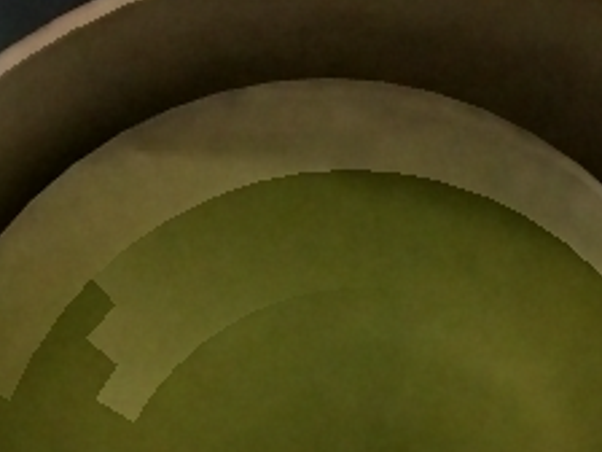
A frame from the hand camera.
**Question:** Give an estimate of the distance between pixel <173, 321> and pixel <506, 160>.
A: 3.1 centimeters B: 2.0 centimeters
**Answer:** A

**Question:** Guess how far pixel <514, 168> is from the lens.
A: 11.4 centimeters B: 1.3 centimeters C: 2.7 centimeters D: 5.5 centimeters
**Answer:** A

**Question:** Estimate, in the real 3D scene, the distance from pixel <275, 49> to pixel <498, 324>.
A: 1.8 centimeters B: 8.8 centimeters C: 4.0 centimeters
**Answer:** C

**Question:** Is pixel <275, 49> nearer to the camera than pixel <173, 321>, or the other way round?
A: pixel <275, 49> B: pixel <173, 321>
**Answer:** B

